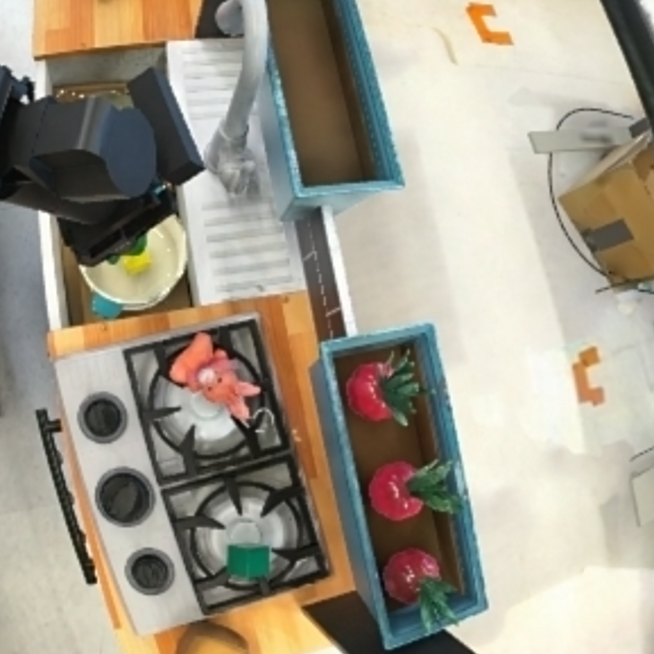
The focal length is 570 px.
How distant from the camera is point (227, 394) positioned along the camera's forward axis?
0.527m

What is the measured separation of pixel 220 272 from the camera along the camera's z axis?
1.949 feet

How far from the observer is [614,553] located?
1388mm

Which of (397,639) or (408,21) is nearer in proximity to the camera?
(397,639)

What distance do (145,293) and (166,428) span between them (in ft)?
0.608

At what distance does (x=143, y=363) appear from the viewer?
0.543 meters

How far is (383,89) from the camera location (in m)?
1.360

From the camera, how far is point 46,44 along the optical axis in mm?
562

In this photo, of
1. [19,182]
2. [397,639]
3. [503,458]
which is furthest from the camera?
[503,458]

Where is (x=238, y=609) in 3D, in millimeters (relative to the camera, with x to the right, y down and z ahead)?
(-95, 299, 550)

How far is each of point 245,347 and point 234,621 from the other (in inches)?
11.53

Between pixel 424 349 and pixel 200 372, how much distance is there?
0.681ft

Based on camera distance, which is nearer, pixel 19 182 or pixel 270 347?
pixel 19 182

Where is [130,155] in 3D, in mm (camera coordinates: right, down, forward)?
(-122, -105, 326)

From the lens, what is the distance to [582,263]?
1477 mm

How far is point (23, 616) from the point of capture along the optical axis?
3.123ft

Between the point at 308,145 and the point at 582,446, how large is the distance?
123.1 centimetres
